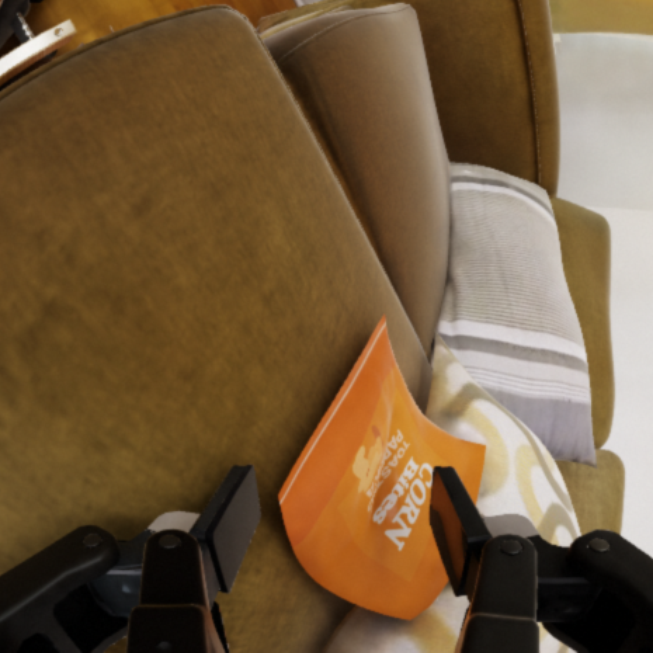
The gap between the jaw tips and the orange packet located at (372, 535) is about 3 inches.
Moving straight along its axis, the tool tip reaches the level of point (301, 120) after 3 inches.
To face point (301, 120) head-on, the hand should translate 1 inch to the left and 6 inches up.
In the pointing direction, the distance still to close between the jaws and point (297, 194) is 2 inches.
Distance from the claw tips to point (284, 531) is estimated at 2 inches.
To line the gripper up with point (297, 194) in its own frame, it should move 1 inch left and 4 inches up.
